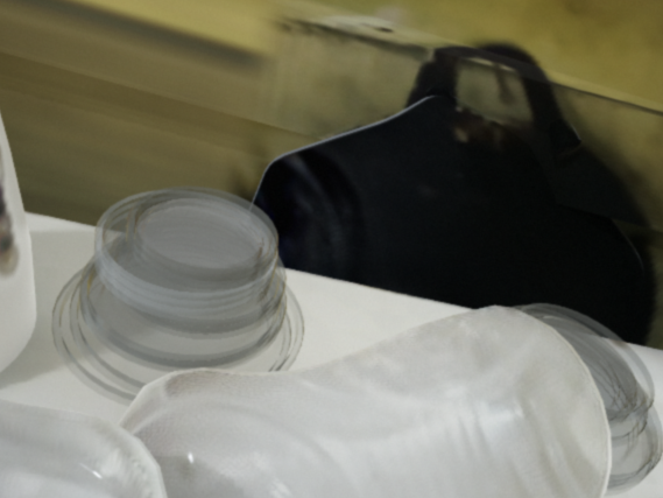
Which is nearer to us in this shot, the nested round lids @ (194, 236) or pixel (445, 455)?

Pixel (445, 455).

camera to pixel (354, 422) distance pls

0.129 m.

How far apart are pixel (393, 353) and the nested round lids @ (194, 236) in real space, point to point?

0.075 m.

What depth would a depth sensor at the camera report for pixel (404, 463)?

0.127 m.

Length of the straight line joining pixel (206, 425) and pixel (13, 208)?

0.087 m.

